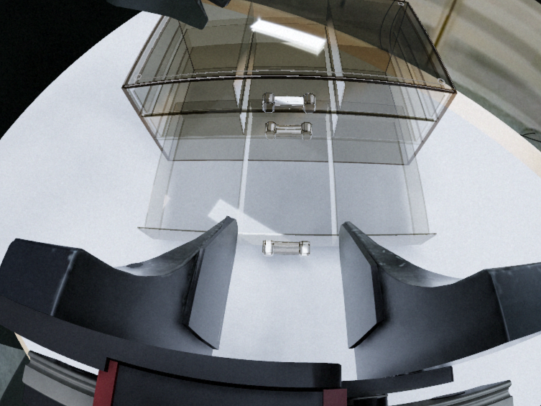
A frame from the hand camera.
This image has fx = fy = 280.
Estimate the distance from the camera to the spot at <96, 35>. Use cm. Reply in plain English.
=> The spot at <96, 35> sits 110.9 centimeters from the camera.
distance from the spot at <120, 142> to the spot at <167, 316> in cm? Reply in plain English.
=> Taking depth into account, the spot at <120, 142> and the spot at <167, 316> are 27.1 centimeters apart.
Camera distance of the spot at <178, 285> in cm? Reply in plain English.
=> Relative to the camera, the spot at <178, 285> sits at a depth of 8.0 centimeters.
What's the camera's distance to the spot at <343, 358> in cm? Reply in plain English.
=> The camera is separated from the spot at <343, 358> by 19.3 centimeters.
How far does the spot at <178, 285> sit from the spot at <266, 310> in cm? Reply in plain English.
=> A straight line from the spot at <266, 310> to the spot at <178, 285> would be 14.6 centimeters long.
